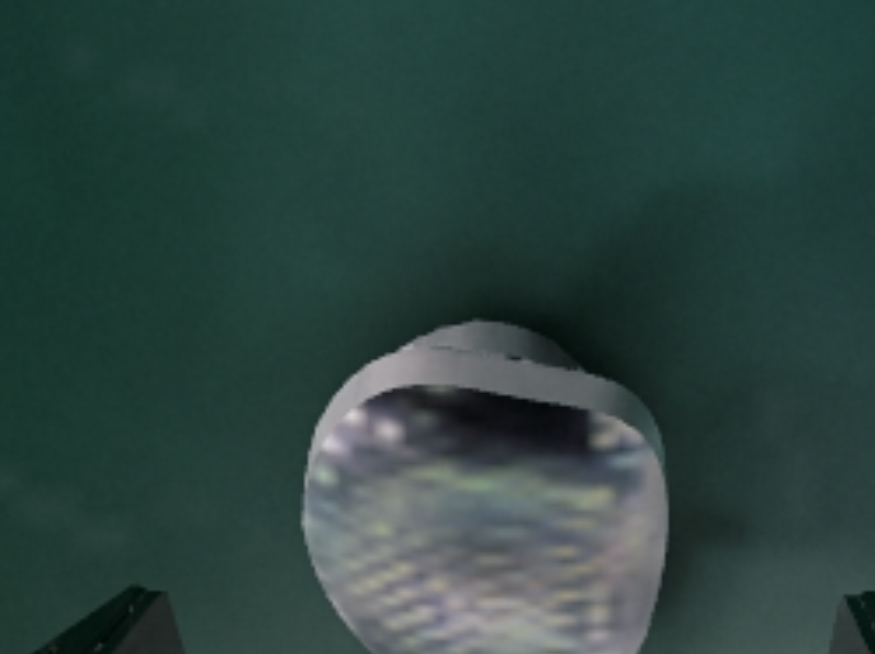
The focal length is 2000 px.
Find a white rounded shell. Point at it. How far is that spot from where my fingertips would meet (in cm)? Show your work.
Where the fingertips would meet: at (497, 572), depth ≈ 14.7 cm
White rounded shell: at (477, 463), depth ≈ 13.3 cm
Ahead = object depth - fingertip depth = 13.3 - 14.7 = -1.4 cm
Right of the fingertips ≈ -0.1 cm
Down from the fingertips ≈ -0.9 cm
Distance = √(ahead² + right² + down²) = √((-1.4)² + (-0.1)² + (-0.9)²) = 1.7 cm
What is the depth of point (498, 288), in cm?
15.3
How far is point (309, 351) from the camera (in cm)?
15.9
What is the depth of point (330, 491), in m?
0.136
